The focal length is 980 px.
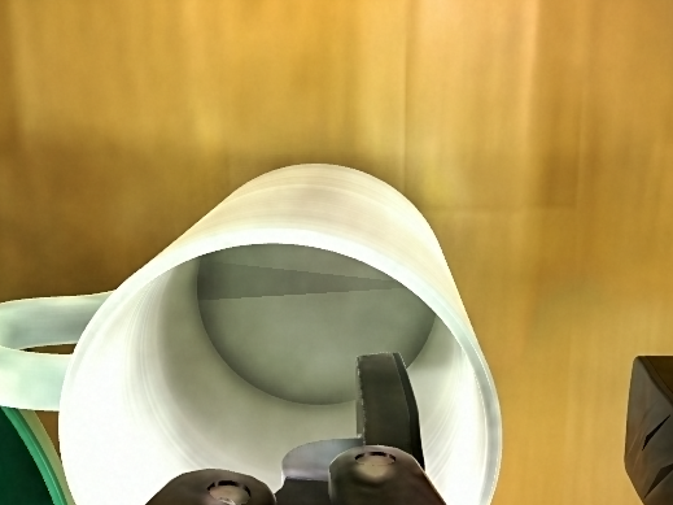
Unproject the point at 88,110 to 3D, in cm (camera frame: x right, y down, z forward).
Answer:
(-5.8, -3.3, 23.2)

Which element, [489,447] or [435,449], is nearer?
[489,447]

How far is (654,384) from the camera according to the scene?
0.15 meters

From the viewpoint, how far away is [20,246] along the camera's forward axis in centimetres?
24.2

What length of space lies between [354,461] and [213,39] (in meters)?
0.13

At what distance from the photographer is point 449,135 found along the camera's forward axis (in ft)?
0.75

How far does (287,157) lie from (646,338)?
0.10 m

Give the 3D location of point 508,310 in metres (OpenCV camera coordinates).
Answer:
(0.042, 0.014, 0.239)

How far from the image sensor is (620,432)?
246 millimetres

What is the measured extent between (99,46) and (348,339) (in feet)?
0.30

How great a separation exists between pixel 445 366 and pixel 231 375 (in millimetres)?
58

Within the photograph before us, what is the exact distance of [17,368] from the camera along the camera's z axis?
169mm

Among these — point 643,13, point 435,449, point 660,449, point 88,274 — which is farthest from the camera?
point 88,274

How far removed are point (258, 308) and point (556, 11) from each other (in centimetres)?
9.8

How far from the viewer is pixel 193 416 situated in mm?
215

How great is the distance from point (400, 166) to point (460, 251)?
25 mm

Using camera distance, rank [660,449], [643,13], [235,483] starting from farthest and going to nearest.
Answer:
[643,13], [660,449], [235,483]

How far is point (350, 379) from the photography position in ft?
0.80

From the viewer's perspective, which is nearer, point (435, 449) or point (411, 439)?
point (411, 439)

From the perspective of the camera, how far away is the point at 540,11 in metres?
0.22

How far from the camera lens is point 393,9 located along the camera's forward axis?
0.22m

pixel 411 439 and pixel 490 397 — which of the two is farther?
pixel 490 397

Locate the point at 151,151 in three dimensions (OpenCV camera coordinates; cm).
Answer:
(-4.4, -2.4, 23.4)
